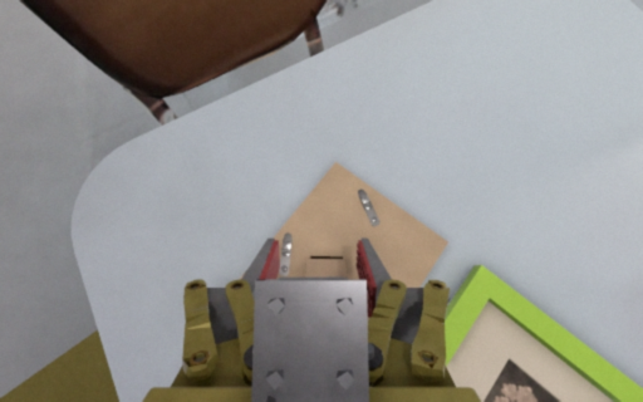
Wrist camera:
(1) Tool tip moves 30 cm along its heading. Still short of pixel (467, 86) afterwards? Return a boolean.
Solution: false
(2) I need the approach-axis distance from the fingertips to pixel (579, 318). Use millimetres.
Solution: 22 mm
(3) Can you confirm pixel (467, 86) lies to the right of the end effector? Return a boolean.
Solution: true
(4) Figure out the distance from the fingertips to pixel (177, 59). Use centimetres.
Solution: 36 cm
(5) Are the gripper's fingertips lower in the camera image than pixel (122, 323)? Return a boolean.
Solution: false
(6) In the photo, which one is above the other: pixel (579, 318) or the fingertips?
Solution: the fingertips
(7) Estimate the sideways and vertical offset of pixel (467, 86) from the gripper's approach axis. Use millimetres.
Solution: right 162 mm; up 125 mm
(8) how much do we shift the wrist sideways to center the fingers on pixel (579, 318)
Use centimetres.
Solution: right 23 cm
